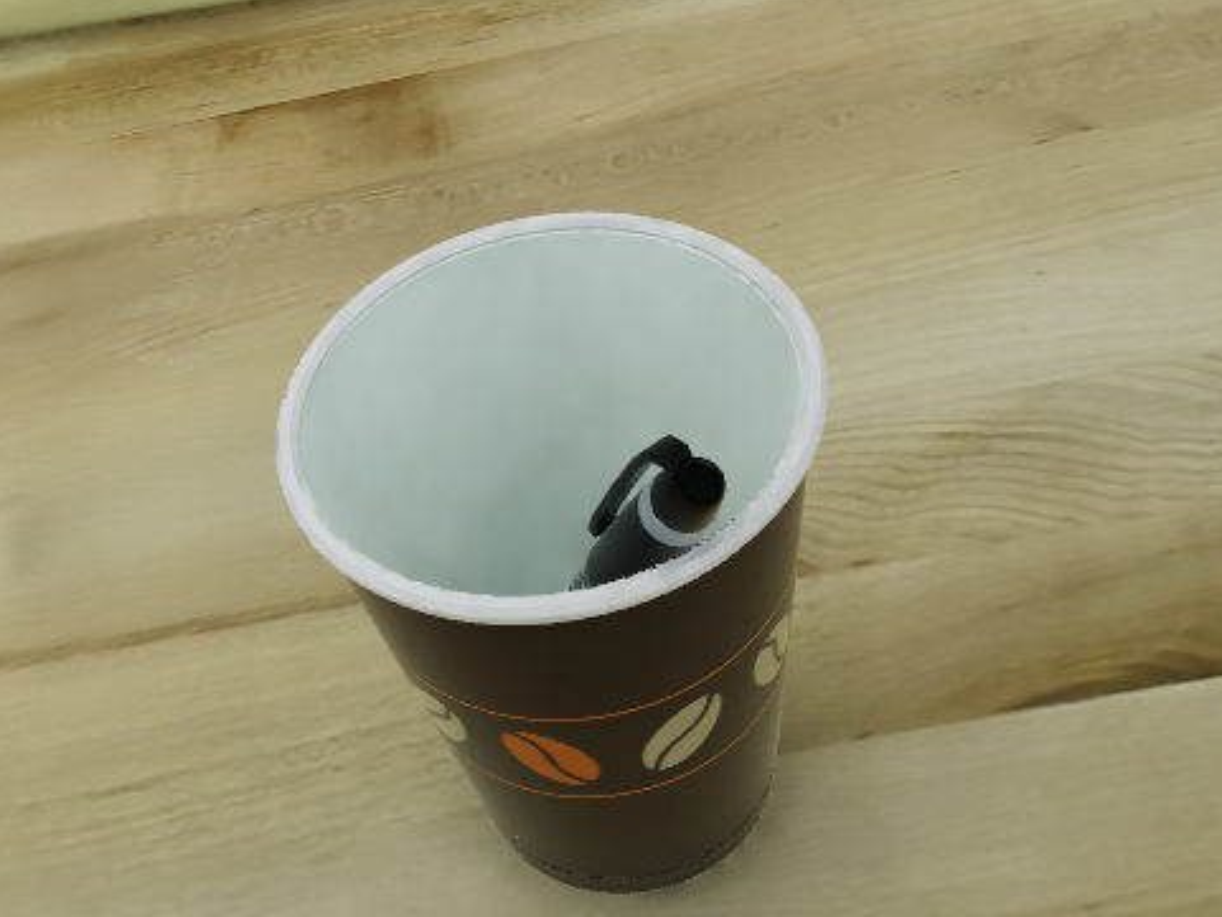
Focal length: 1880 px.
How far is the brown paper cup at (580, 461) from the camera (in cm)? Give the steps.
Real size ≈ 11.2 cm
Endpoints: (438, 244), (777, 760)
Size in the image = √((777 - 438)² + (760 - 244)²) = 617 px
Distance = focal length × real size / size in the image = 1880 × 11.2 / 617 = 34.1 cm
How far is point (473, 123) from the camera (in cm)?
53.7
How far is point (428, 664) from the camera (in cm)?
30.3
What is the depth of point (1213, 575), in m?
0.385
